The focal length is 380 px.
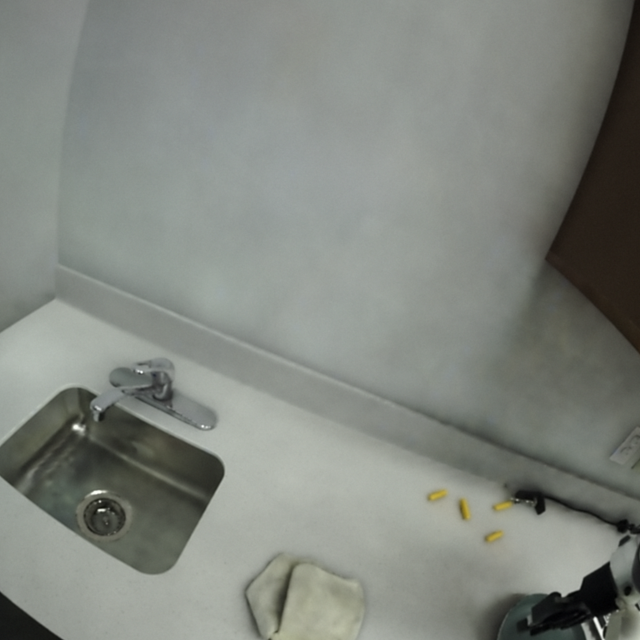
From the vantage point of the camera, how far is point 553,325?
62.0 cm

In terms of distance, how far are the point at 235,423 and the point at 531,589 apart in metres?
0.711

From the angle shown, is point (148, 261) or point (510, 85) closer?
point (510, 85)

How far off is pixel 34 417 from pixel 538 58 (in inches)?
43.05

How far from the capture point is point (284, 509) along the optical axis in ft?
1.891

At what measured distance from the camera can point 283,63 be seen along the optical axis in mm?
529

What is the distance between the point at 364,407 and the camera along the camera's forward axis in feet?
2.527

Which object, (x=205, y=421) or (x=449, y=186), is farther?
(x=205, y=421)

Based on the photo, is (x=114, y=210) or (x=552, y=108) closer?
(x=552, y=108)

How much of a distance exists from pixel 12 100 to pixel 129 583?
960 mm

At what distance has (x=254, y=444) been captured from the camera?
2.229 ft

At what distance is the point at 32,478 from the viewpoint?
1.808ft

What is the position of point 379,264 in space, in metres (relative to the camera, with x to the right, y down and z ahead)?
(0.104, -0.097, 0.651)

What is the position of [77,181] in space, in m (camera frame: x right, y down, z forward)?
(-0.542, -0.328, 0.693)

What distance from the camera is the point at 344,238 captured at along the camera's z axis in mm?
644

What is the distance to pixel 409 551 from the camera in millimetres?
568

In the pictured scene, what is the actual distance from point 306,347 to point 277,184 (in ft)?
1.059
